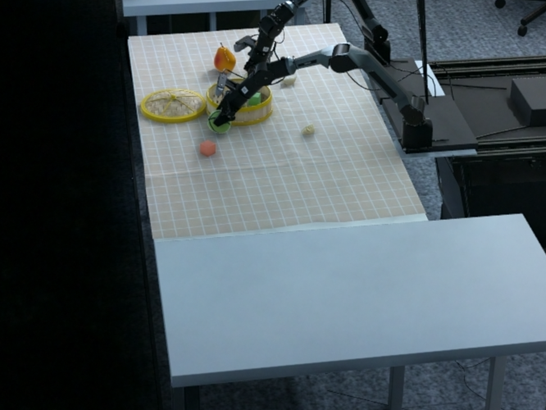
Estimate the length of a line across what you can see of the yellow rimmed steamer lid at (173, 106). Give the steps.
Real size ≈ 22.0 cm
Edges: (140, 106), (206, 106)
Size in the image = 206 − 140 = 66 px
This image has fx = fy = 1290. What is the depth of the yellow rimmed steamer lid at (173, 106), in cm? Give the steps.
Depth = focal length × real size ÷ size in the image = 1290 × 22.0 ÷ 66 = 430.0 cm
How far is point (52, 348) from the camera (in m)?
4.414
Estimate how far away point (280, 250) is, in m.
3.616
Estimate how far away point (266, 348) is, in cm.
324.6
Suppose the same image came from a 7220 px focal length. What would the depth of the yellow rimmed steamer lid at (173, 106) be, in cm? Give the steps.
Depth = focal length × real size ÷ size in the image = 7220 × 22.0 ÷ 66 = 2406.7 cm
